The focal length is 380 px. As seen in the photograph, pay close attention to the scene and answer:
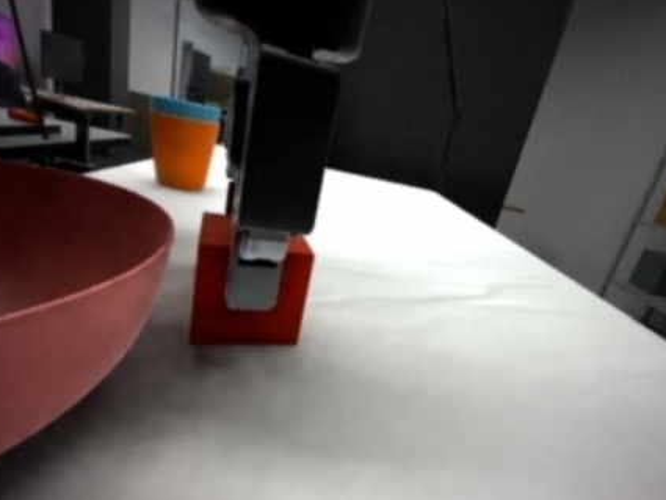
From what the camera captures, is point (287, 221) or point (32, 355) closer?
point (32, 355)

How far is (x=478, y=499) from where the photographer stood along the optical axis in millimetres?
134

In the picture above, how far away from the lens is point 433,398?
184 mm

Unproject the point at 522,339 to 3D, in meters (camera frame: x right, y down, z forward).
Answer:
(0.139, 0.065, 0.268)

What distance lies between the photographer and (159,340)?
7.38 inches

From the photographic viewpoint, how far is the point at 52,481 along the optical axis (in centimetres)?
11.5

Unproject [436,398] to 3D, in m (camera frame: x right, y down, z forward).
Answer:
(0.052, 0.074, 0.184)

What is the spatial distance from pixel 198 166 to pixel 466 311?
0.349 m

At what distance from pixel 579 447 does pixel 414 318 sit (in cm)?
11.9

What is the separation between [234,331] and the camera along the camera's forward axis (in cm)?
19.2

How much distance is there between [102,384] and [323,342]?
10.5 cm

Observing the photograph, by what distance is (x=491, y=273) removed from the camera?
0.411 m

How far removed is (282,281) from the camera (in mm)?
189

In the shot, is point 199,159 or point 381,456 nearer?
point 381,456

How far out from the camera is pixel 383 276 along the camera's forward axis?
33.3cm

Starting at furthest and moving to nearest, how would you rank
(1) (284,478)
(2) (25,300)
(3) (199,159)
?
1. (3) (199,159)
2. (2) (25,300)
3. (1) (284,478)

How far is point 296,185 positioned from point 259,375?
0.311 ft
